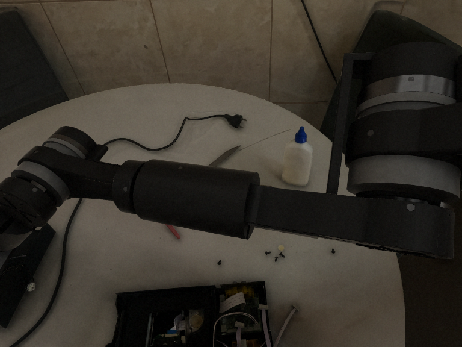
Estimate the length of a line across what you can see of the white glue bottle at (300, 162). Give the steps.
Real size ≈ 5.3 cm
Edges: (283, 160), (311, 164)
Size in the image = √((311 - 283)² + (164 - 160)²) = 28 px
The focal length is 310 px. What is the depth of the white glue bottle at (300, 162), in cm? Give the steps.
Distance = focal length · real size / size in the image = 310 · 5.3 / 28 = 58.7 cm
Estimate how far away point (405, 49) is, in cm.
23.9
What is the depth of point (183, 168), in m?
0.278
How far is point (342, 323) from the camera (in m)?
0.461
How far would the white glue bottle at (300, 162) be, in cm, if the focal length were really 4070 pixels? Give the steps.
Distance = focal length · real size / size in the image = 4070 · 5.3 / 28 = 770.4 cm
